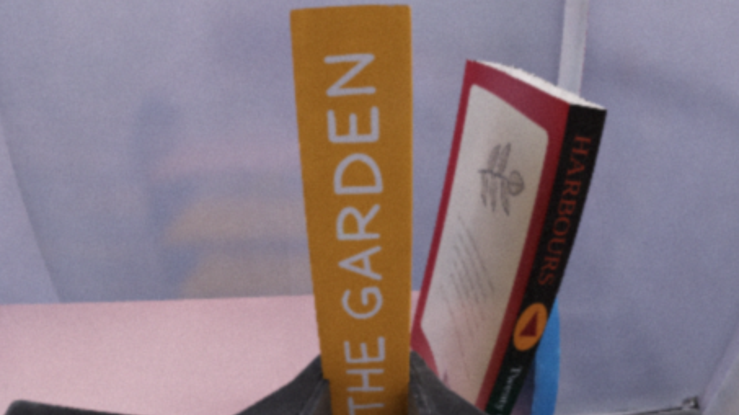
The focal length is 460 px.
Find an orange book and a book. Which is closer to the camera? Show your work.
Orange book: pixel (345, 43), depth: about 7.4 cm
Book: pixel (539, 151), depth: about 14.4 cm
Compare the depths: 7.4 < 14.4
Closer to the camera: orange book
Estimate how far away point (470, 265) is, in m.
0.226
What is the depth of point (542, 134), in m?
0.141
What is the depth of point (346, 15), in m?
0.072
